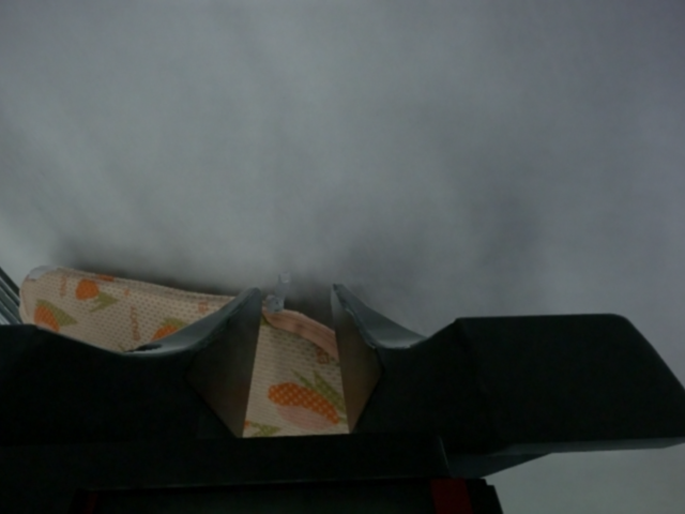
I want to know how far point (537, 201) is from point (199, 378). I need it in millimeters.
126 mm
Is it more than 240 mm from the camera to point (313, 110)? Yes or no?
no
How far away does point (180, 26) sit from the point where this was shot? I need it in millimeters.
128 mm
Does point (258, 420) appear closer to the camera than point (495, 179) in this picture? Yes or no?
no
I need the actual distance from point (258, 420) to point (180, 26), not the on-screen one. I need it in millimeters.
192 mm
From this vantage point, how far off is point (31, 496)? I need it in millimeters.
21 mm
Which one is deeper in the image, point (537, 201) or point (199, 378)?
point (537, 201)
